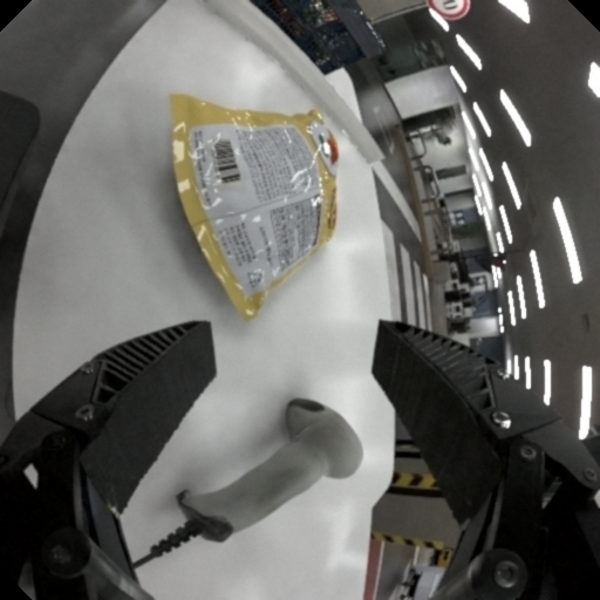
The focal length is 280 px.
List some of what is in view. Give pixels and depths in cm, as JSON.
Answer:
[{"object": "gray barcode scanner", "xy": [231, 508], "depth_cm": 13.1}, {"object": "white divider strip", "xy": [251, 18], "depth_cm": 24.8}, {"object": "dark blue crate", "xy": [358, 31], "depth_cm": 30.3}, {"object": "yellow snack bag", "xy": [246, 238], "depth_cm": 19.3}]

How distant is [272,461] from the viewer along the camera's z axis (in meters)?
0.18

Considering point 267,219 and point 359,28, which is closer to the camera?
point 267,219

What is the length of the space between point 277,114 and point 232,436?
0.29 meters

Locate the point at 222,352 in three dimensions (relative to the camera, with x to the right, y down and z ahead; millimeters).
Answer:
(-61, 41, 207)

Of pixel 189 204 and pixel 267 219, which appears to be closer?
pixel 189 204

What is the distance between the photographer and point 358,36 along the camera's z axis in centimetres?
31.5

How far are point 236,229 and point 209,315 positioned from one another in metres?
0.07

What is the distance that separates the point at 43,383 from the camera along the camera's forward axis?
0.10 m

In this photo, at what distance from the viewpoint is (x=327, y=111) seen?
1.531 ft

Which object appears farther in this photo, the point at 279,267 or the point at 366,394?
the point at 366,394

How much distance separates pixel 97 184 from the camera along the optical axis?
0.440ft

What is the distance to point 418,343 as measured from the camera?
85 mm

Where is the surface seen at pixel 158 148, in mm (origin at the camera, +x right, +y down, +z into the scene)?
(-110, -118, 173)

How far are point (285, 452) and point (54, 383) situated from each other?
16.6 cm

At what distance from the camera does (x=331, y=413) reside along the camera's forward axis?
0.21 metres

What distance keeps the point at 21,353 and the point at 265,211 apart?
18.5 centimetres

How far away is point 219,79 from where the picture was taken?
232mm
